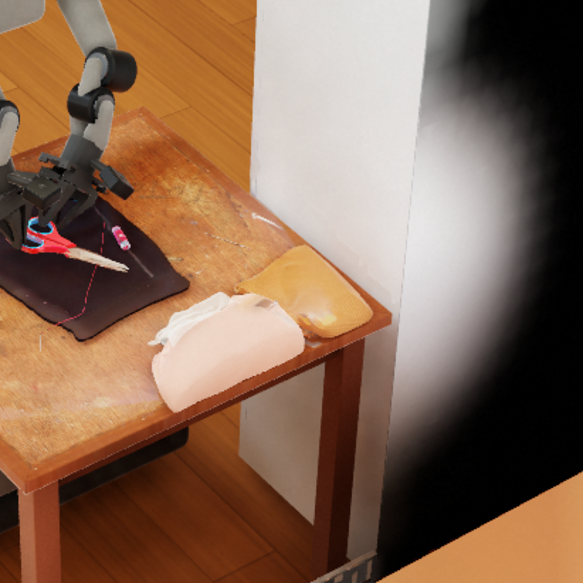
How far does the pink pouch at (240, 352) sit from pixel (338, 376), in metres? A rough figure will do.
0.3m
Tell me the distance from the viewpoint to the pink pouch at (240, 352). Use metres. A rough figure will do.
3.2m
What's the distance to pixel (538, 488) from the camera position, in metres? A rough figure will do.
4.0m
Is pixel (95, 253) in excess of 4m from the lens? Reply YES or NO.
NO
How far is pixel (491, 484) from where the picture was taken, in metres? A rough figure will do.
3.9m
